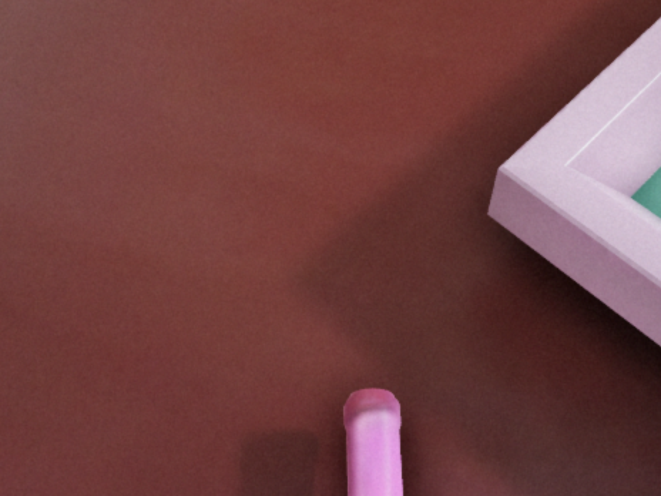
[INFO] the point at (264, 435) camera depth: 123 mm
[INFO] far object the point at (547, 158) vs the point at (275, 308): the point at (275, 308)
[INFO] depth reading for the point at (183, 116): 154 mm
